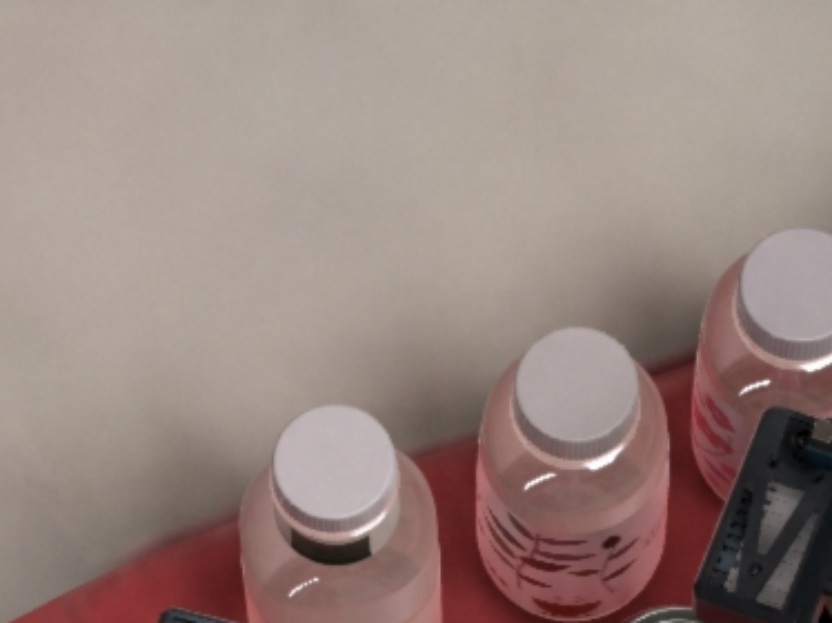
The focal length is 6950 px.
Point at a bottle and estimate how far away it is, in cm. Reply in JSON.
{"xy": [541, 503], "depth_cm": 232.2}
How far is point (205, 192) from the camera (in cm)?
250.0
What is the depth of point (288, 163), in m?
2.502
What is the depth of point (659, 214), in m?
2.494
